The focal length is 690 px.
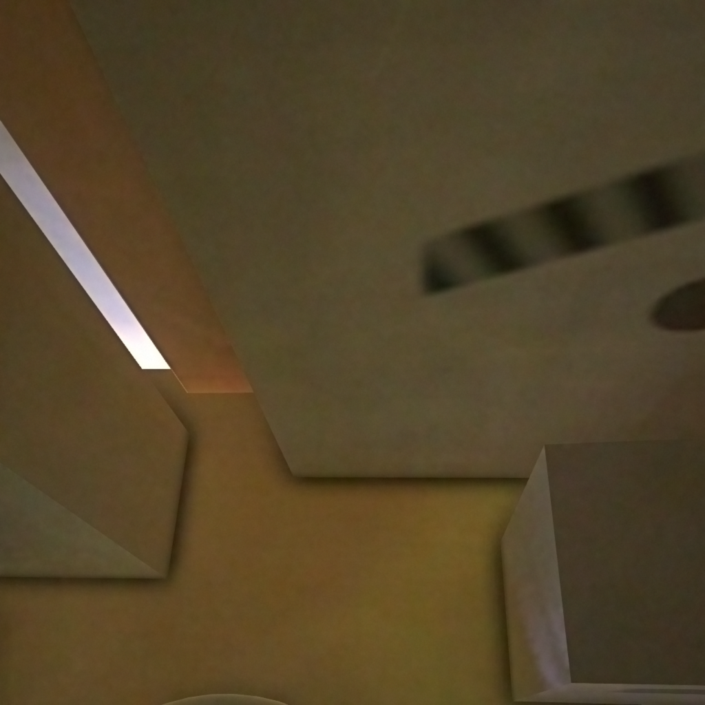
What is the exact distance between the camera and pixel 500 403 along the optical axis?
6.96 inches

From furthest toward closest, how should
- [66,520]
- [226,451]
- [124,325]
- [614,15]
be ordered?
[124,325], [226,451], [66,520], [614,15]

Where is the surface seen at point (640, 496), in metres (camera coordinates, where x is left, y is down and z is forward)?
(-0.057, 0.028, 0.136)

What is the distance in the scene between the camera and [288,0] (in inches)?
3.16

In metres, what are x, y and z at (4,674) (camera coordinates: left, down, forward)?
(0.107, 0.099, 0.213)

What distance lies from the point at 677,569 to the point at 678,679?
1.9 centimetres

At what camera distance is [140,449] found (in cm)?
20.2

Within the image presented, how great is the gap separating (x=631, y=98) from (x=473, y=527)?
0.160 m

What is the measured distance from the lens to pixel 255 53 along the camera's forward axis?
0.285 ft

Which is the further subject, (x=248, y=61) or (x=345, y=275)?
(x=345, y=275)

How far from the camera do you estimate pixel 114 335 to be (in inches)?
7.34

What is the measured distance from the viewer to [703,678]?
0.120 meters

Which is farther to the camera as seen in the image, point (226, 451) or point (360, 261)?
point (226, 451)

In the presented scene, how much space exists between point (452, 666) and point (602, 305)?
0.125 meters

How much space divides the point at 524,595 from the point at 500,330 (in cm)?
7.2

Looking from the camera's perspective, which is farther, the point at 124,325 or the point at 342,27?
the point at 124,325

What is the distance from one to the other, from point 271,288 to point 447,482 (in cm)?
12.2

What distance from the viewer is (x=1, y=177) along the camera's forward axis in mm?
136

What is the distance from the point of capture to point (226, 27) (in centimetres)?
8.4

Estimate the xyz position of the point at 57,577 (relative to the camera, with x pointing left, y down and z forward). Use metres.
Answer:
(0.096, 0.073, 0.226)

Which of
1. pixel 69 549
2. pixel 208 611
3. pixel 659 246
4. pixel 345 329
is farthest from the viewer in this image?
pixel 208 611

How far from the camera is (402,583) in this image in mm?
217
